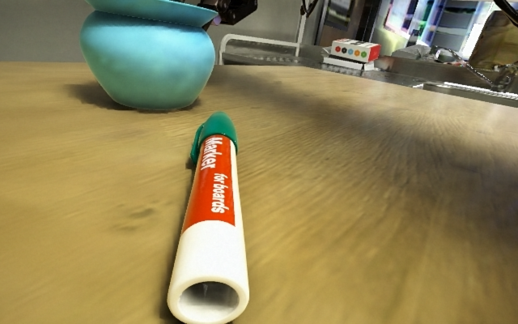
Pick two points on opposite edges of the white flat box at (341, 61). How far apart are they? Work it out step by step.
Physical size ≈ 20.9 cm
Edge pixels: (323, 58), (373, 66)
Size in the image = sqrt((373 - 323)^2 + (66 - 58)^2) = 51 px
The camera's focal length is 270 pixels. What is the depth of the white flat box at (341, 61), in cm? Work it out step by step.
Distance from the camera = focal length * physical size / size in the image = 270 * 20.9 / 51 = 110.6 cm
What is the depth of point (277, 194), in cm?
12.0
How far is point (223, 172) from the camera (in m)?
0.095
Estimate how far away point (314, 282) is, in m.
0.078
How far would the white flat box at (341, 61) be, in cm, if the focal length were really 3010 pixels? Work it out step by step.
Distance from the camera = focal length * physical size / size in the image = 3010 * 20.9 / 51 = 1233.5 cm
